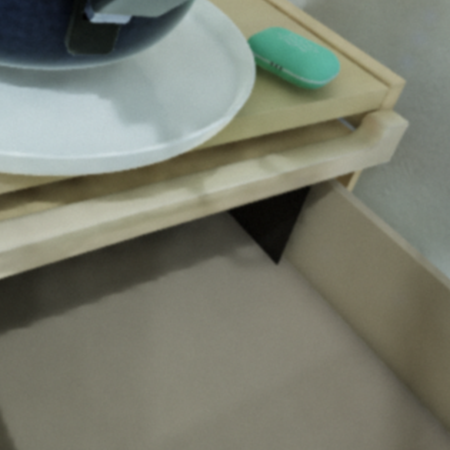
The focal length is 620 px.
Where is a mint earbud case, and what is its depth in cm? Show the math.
Pixel: (302, 62)
Edges: (251, 36), (334, 78)
Apparent span = sqrt((334 - 251)^2 + (78 - 36)^2) = 93 px
Physical span ≈ 5.9 cm
Depth = focal length * physical span / apparent span = 620 * 5.9 / 93 = 39.3 cm
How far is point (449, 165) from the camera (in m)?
0.54
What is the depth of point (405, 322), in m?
0.43
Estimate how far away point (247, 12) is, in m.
0.49
